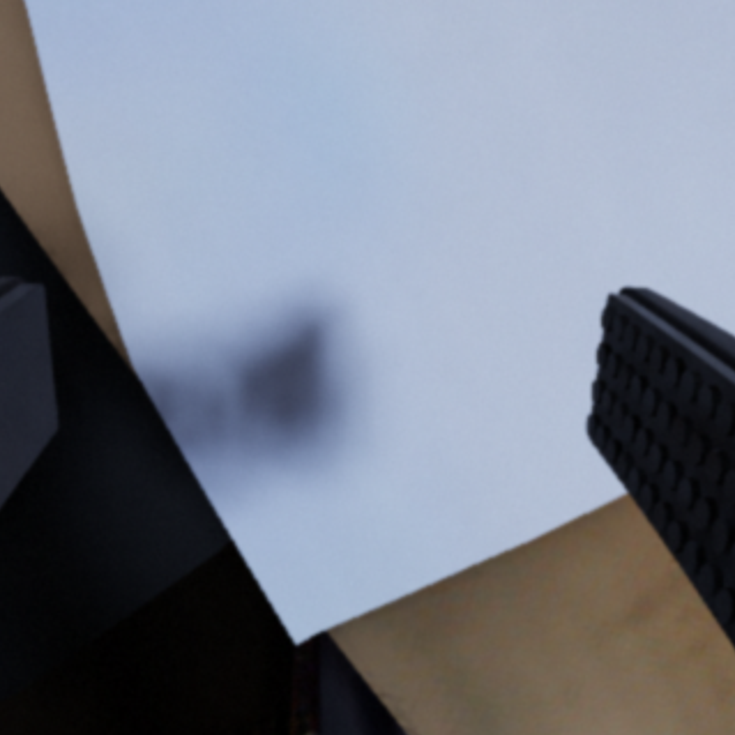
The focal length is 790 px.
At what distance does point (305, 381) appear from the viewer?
0.755 feet

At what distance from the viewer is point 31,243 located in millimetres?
564

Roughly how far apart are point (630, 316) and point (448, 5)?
15.6 centimetres

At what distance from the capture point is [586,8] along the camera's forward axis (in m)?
0.214

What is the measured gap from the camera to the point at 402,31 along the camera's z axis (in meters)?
0.213

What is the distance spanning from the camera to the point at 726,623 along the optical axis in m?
0.062

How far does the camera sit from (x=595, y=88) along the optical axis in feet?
0.720

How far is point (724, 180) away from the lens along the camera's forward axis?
0.227 metres

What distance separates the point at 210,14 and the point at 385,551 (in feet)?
0.560

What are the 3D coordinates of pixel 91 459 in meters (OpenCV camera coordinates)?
(-0.221, 0.072, 0.599)

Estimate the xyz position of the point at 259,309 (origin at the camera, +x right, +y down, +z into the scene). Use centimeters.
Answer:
(-3.1, -1.7, 22.5)

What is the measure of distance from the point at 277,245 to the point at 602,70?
0.111m

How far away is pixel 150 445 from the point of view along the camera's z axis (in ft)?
1.970

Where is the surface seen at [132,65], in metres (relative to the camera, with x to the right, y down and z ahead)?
(-0.066, -0.089, 0.209)

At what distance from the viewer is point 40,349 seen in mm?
92
